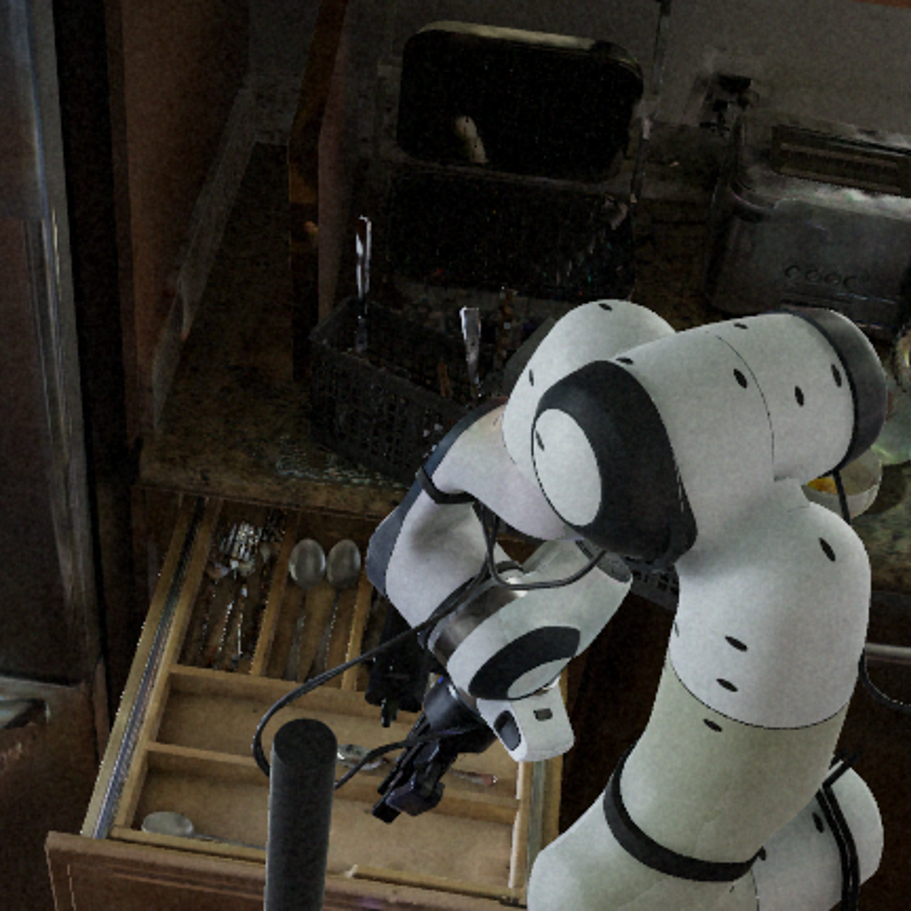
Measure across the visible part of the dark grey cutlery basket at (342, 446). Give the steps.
True size ≈ 16.7 cm
Edge pixels: (352, 459), (413, 318)
Size in the image = √((413 − 352)² + (459 − 318)²) = 154 px
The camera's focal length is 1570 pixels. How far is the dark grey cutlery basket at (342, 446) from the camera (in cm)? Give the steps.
Depth = focal length × true size / size in the image = 1570 × 16.7 / 154 = 170.3 cm
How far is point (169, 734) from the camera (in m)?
1.574
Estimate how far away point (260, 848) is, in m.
1.485
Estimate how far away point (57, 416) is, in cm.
146.1
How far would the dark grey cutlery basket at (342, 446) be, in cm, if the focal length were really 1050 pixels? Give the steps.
Depth = focal length × true size / size in the image = 1050 × 16.7 / 154 = 113.9 cm
